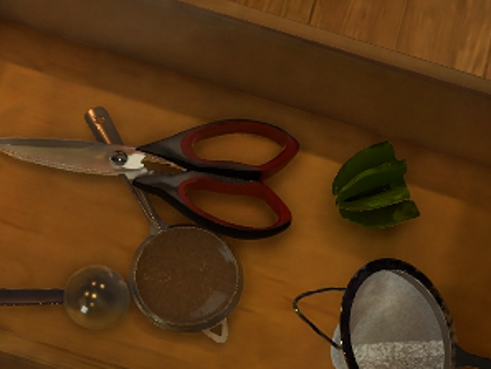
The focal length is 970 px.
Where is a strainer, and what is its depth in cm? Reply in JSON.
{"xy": [197, 257], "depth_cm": 64.2}
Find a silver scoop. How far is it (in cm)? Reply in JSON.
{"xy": [98, 285], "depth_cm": 63.3}
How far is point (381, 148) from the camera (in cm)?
64.9
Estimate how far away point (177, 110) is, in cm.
70.2
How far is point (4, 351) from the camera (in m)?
0.544
